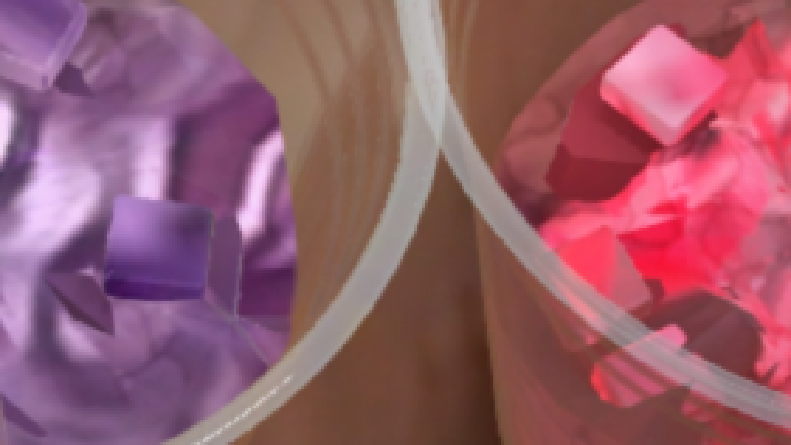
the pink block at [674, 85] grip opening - 1 centimeter.
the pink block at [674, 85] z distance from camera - 39 centimeters.
